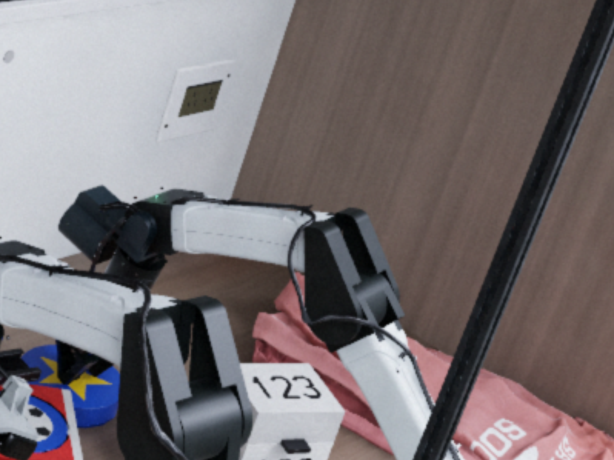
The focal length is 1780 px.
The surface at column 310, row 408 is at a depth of 7 feet.
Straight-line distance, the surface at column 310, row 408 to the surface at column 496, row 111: 2 feet.
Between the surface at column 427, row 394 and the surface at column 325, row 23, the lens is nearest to the surface at column 427, row 394.
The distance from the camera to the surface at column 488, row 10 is 8 feet.
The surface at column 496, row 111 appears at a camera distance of 8 feet.
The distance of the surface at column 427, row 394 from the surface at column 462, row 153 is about 2 feet.
